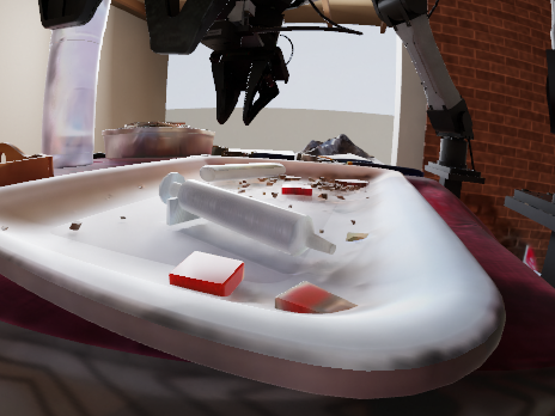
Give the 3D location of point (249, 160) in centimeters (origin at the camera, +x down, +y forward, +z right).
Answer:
(-4.7, 32.0, -2.8)

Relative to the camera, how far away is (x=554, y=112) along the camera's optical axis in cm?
19.7

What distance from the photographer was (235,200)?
11.0 cm

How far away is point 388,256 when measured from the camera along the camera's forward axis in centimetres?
8.6

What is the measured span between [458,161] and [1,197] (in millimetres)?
720

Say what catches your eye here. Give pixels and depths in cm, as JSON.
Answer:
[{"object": "small red tile chip", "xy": [212, 268], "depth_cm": 7.6}, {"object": "white cylinder", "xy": [248, 169], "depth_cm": 25.8}, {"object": "plastic syringe", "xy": [282, 225], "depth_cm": 9.7}]

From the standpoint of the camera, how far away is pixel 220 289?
0.07 m

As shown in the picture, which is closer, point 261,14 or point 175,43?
point 175,43

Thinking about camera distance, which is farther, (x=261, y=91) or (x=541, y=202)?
(x=261, y=91)

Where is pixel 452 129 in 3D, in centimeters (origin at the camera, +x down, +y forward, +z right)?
(-16.4, 59.0, 36.2)

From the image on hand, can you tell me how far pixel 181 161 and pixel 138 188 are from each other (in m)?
0.08

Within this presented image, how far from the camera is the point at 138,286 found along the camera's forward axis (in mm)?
45

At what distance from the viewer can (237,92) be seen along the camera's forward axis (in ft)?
1.45

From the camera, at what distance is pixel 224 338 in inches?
1.36

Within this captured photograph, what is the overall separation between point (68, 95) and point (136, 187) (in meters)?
0.31

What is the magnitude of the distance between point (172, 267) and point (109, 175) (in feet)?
0.43

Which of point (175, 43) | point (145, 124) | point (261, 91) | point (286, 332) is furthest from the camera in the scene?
point (145, 124)

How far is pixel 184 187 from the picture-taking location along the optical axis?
12.5 centimetres
